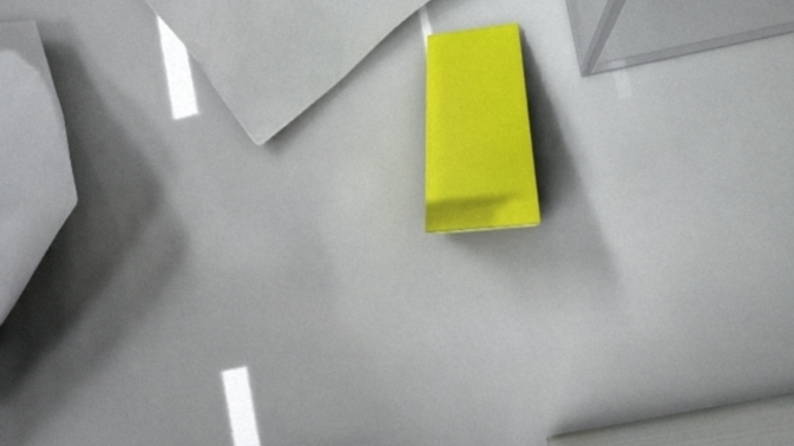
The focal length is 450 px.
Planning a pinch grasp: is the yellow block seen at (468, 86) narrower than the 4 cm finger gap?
Yes
